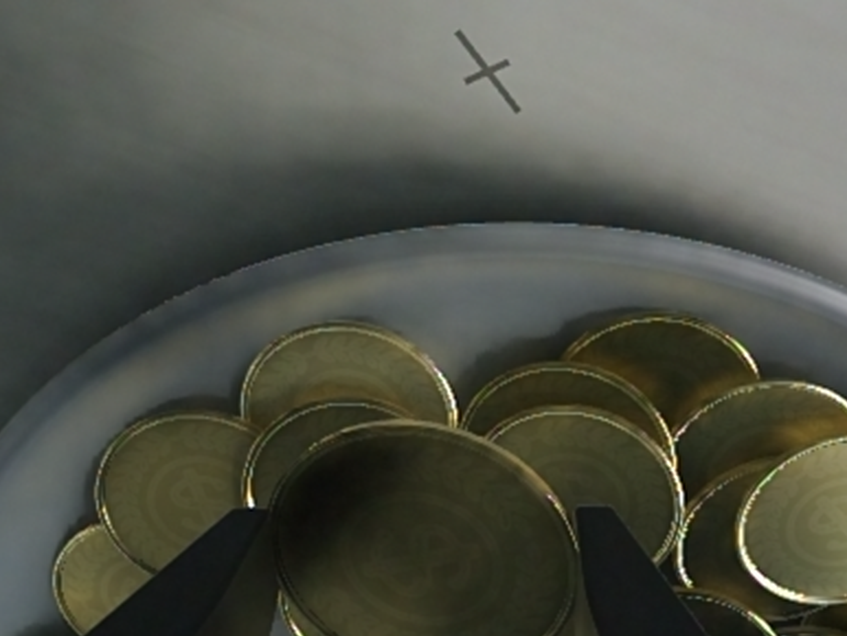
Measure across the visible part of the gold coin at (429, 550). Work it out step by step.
True size ≈ 3.2 cm
Opposite edges: (274, 550), (576, 550)
Size in pixels = 576 - 274 = 302 px
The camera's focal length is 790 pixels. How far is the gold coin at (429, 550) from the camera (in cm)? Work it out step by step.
Depth = focal length · true size / size in pixels = 790 · 3.2 / 302 = 8.4 cm
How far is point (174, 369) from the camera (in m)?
0.116
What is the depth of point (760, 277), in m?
0.098
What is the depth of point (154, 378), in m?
0.115
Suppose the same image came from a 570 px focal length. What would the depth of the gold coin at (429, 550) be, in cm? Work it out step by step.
Depth = focal length · true size / size in pixels = 570 · 3.2 / 302 = 6.0 cm
